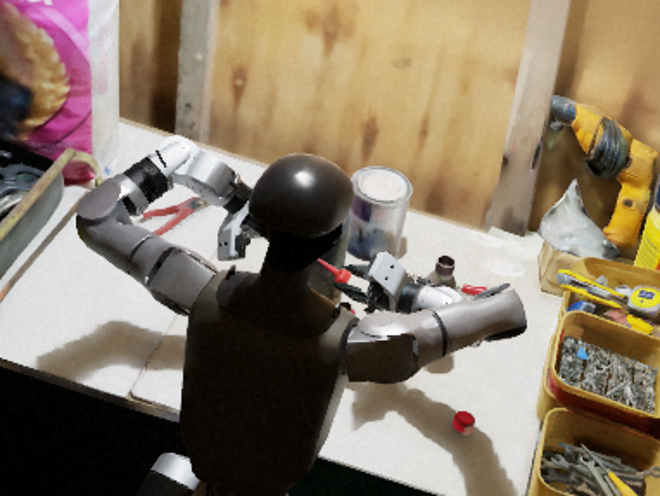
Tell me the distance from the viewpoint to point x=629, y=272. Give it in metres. Maybe 2.03 m.
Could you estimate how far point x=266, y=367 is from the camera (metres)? That's 1.48 m.
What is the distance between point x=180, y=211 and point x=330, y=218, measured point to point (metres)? Straight line: 0.78 m.
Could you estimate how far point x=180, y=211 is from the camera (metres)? Close to 2.13 m.
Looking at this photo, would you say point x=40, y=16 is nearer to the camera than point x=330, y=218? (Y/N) N
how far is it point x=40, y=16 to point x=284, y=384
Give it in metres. About 0.77 m apart.
